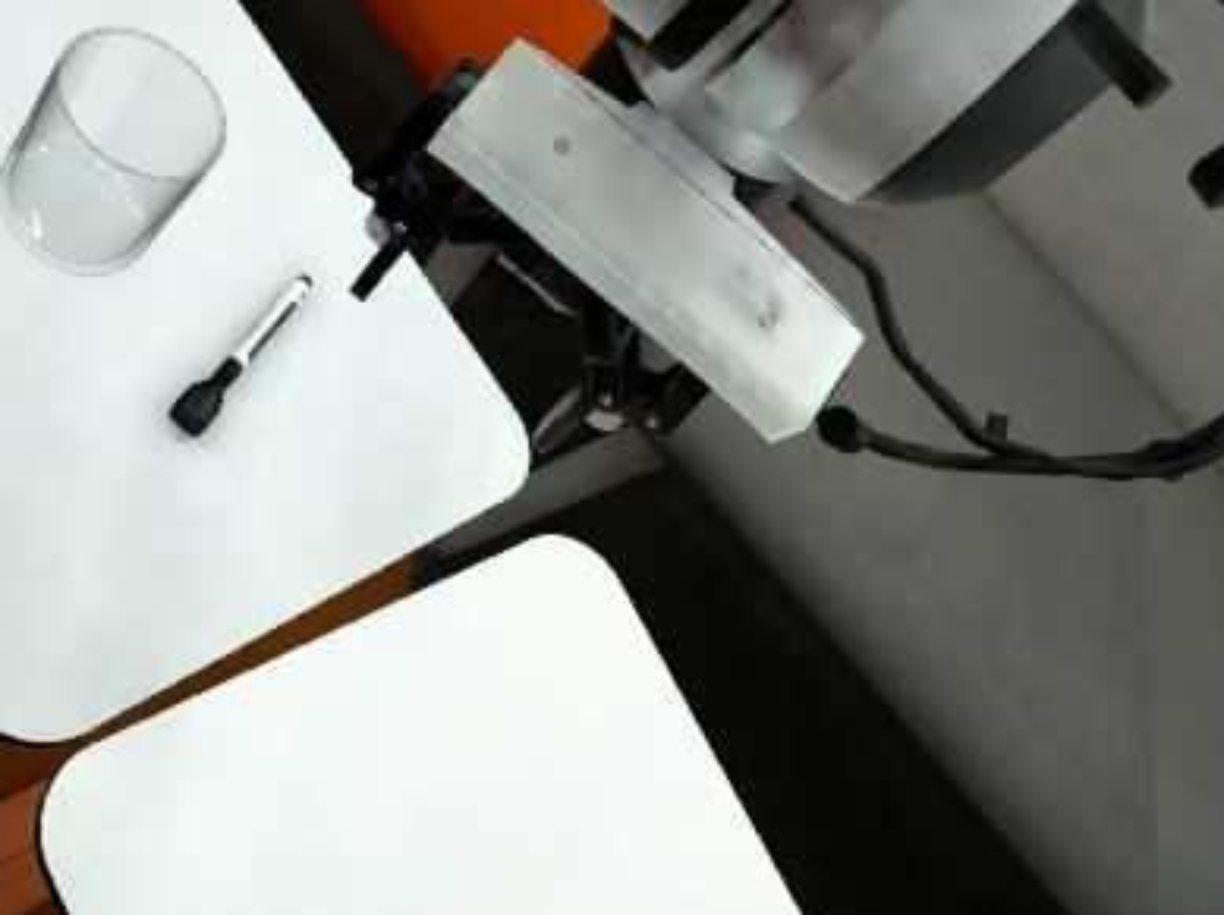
### How long is it, the glass cup? A rough figure will do.
0.12 m

### Looking at the glass cup, how wide is it? A rough figure will do.
0.08 m

